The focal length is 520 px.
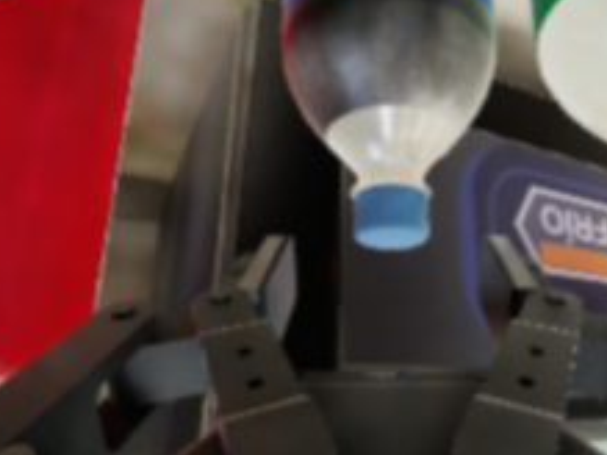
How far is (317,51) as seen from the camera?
0.647 feet

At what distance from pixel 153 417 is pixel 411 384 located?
0.059m

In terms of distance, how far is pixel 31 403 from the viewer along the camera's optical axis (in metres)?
0.089

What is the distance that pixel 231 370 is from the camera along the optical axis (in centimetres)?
8.4

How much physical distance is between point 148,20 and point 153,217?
1.511 feet

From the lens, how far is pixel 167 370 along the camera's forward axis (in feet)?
0.376

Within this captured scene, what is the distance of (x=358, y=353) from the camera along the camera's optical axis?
0.338 m

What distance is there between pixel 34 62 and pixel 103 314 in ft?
0.779

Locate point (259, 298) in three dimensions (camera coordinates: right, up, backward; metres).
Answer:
(-0.009, -0.017, -0.125)

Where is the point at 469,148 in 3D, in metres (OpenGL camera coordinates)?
(0.146, 0.068, -0.424)

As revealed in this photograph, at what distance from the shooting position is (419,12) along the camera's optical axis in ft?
0.597

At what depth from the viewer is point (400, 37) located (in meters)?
0.183

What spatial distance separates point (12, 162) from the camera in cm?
28.7

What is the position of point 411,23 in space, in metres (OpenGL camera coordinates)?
(0.041, 0.073, -0.182)

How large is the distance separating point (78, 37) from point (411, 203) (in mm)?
222

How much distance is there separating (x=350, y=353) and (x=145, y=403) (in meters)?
0.234

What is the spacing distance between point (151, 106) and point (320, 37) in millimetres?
642

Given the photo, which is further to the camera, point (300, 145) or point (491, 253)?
point (300, 145)

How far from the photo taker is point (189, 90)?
74.3cm
